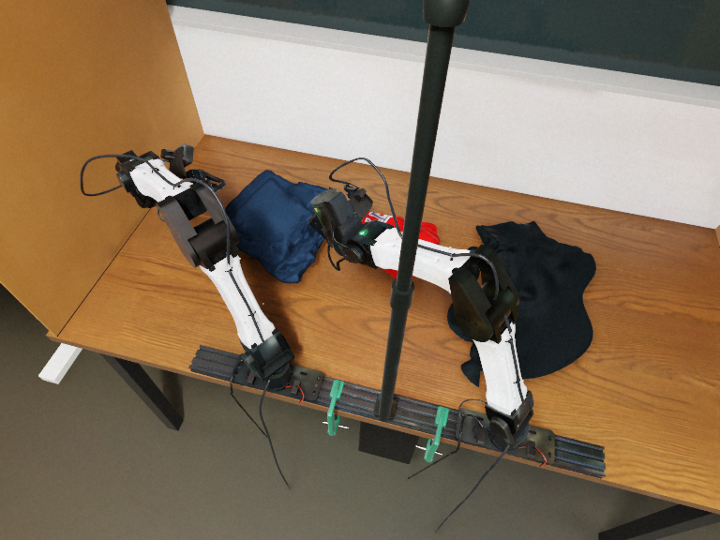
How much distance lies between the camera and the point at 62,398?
1.796 m

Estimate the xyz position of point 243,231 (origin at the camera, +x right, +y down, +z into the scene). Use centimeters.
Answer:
(-30.9, -10.3, 124.9)

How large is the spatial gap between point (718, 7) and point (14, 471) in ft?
7.959

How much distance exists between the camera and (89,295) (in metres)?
1.201

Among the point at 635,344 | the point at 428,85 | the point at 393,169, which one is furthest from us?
the point at 393,169

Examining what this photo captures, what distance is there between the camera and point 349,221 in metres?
0.887

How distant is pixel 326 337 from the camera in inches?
45.04

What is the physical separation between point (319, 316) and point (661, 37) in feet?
3.407

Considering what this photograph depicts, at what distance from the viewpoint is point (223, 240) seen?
0.825 metres

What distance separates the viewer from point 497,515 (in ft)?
5.208

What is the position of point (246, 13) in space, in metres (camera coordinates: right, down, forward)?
(-0.314, -0.707, 1.304)

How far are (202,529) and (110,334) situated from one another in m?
0.808

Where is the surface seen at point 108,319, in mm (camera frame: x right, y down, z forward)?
(-618, 121, 1161)

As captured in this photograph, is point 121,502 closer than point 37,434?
Yes

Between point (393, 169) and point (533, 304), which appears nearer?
point (533, 304)

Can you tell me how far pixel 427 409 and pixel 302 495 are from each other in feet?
2.723

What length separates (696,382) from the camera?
1.092 meters

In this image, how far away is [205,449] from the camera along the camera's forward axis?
1.695m

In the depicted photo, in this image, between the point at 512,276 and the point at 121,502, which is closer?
the point at 512,276

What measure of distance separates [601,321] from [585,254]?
0.638 feet

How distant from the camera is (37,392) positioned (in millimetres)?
1810

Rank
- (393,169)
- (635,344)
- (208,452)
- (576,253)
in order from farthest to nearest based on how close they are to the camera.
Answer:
(208,452), (393,169), (576,253), (635,344)

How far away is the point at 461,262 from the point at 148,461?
1471 mm
